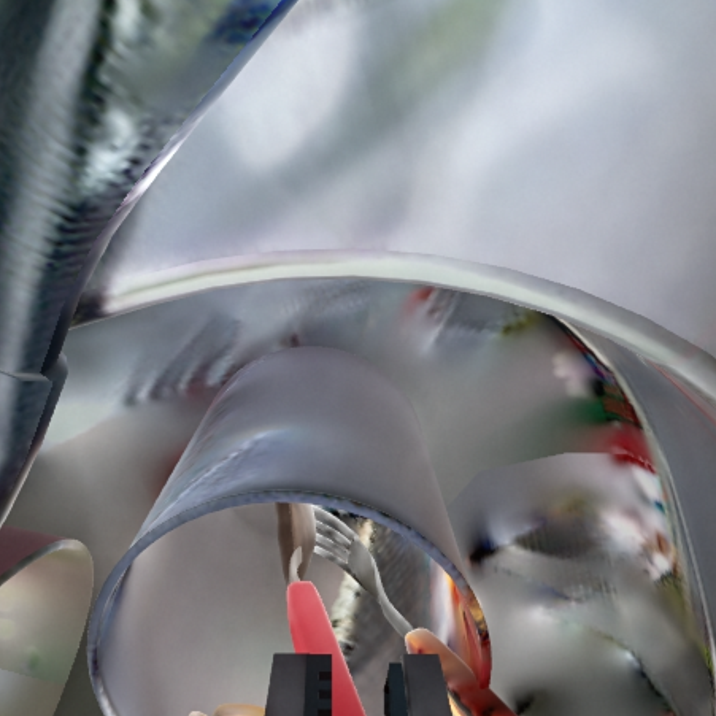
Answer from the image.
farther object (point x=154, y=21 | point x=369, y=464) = Point x=369, y=464.
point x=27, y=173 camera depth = 4.1 inches.
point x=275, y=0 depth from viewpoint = 3.7 inches.
